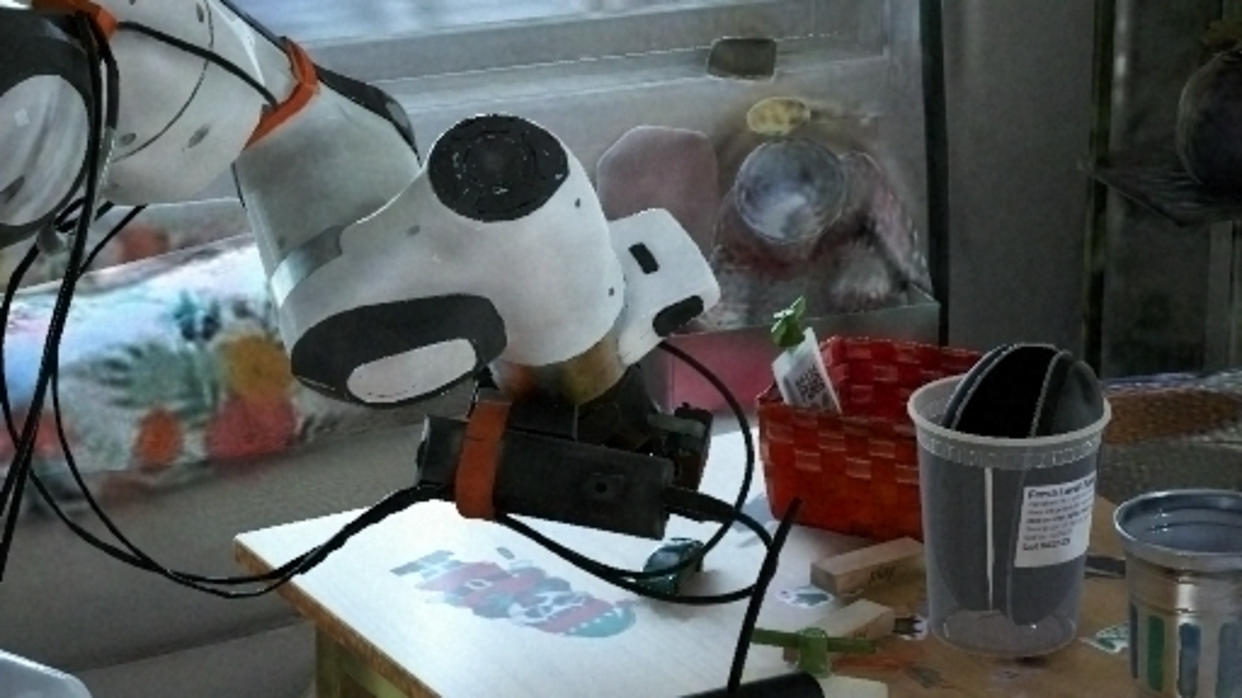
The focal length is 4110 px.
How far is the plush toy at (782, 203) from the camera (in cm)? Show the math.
Real size ≈ 16.1 cm
Opposite edges: (762, 271), (810, 115)
Size in the image = sqrt((810 - 762)^2 + (271 - 115)^2) = 163 px
Distance from the camera = focal length * real size / size in the image = 4110 * 16.1 / 163 = 406.0 cm
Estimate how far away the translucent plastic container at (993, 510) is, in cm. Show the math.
Real size ≈ 9.6 cm
Opposite edges: (922, 506), (1088, 533)
Size in the image = sqrt((1088 - 922)^2 + (533 - 506)^2) = 168 px
Distance from the camera = focal length * real size / size in the image = 4110 * 9.6 / 168 = 234.9 cm
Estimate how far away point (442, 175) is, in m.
2.084
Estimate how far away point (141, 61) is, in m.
1.880
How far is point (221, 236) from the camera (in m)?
3.794
